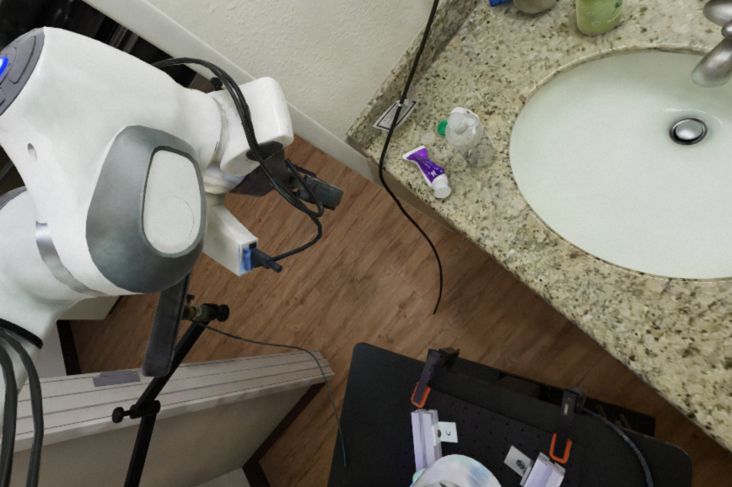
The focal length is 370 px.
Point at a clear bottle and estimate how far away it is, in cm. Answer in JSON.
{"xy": [470, 144], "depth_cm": 60.9}
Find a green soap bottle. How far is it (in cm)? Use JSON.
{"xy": [604, 3], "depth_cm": 58.2}
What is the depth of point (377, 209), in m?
1.791
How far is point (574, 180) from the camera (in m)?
0.727
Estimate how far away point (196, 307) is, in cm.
59.3
